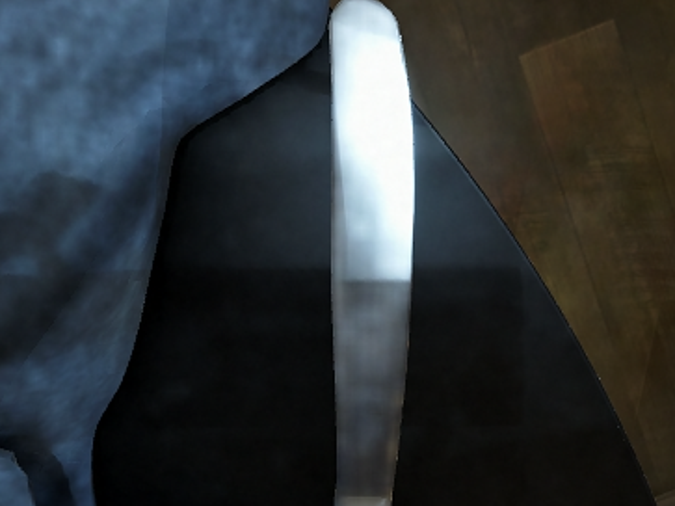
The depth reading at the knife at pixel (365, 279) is 12 cm.
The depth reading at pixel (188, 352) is 19 cm.
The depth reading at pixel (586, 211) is 90 cm.
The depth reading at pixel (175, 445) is 20 cm.
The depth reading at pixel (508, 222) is 91 cm.
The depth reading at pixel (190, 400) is 20 cm.
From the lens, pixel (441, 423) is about 19 cm away.
